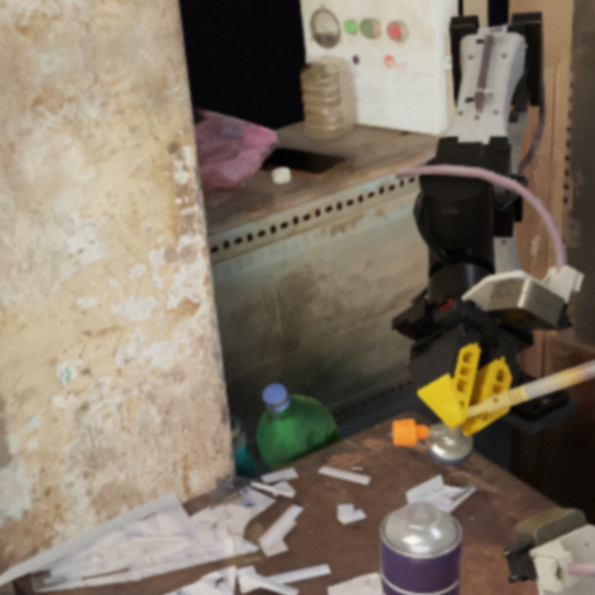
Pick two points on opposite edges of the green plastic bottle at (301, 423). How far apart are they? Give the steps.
Actual span ~ 9.4 cm
Endpoints: (258, 443), (329, 411)
Apparent span = sqrt((329 - 258)**2 + (443 - 411)**2) = 78 px
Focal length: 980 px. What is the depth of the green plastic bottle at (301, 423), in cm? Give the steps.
Distance from the camera = focal length * actual span / apparent span = 980 * 9.4 / 78 = 118.1 cm
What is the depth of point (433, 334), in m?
0.799
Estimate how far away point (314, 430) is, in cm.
115.9
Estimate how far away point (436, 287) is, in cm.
82.4
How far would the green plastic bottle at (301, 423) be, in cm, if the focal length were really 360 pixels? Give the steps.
Distance from the camera = focal length * actual span / apparent span = 360 * 9.4 / 78 = 43.4 cm
